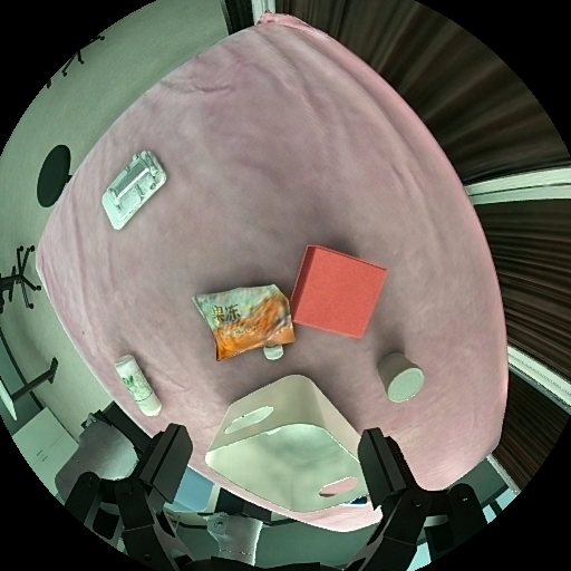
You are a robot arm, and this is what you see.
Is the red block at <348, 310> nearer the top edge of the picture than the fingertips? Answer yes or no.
yes

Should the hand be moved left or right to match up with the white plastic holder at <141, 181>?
left

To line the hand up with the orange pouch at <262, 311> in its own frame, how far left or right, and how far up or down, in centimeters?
left by 1.9 cm; up by 1.6 cm

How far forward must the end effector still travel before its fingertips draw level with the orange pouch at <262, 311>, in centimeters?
15.0 cm

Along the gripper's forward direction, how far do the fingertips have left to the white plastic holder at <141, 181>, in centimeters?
16.9 cm

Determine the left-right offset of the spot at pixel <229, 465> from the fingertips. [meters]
left by 0.070 m

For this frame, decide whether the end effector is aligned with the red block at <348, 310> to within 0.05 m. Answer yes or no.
no

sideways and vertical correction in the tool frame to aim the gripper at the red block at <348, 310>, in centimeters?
right by 6.2 cm; up by 3.1 cm

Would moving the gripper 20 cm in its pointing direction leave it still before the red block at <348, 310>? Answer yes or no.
no

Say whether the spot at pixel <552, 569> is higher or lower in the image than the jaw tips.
lower

